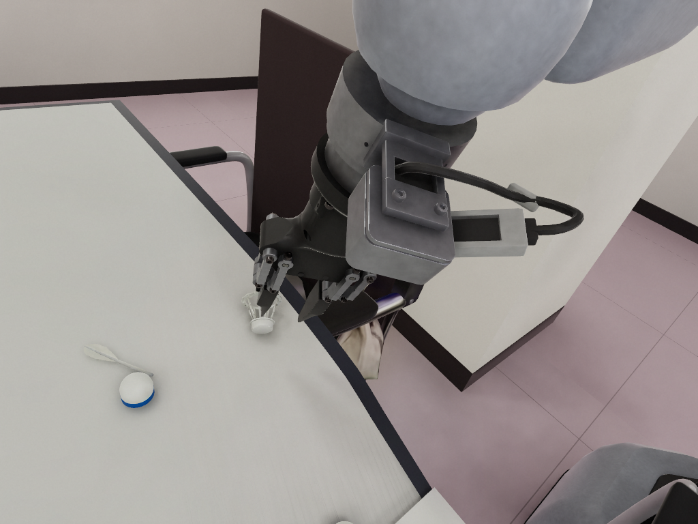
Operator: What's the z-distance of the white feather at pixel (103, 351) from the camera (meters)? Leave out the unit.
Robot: 0.401
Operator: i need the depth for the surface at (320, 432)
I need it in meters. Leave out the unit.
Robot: 0.380
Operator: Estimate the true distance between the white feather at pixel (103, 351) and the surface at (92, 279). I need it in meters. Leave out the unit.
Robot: 0.108
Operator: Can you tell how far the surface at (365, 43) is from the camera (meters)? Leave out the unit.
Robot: 0.174
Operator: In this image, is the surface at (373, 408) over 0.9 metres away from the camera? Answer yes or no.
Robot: no
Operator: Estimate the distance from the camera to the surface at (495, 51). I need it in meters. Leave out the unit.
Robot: 0.149
